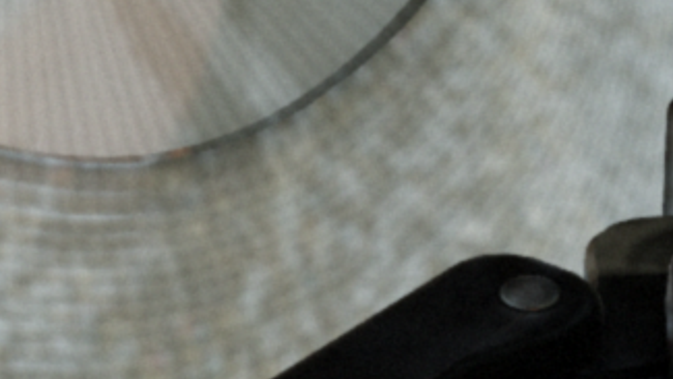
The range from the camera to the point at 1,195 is 51 cm.
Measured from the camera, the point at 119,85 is 50 cm away.
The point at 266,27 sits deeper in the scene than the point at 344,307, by 8 cm.
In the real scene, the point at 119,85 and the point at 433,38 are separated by 11 cm, point to point.
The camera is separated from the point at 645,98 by 26 cm.
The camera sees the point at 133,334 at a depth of 45 cm.
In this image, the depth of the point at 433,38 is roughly 47 cm.
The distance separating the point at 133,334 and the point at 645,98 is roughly 23 cm.
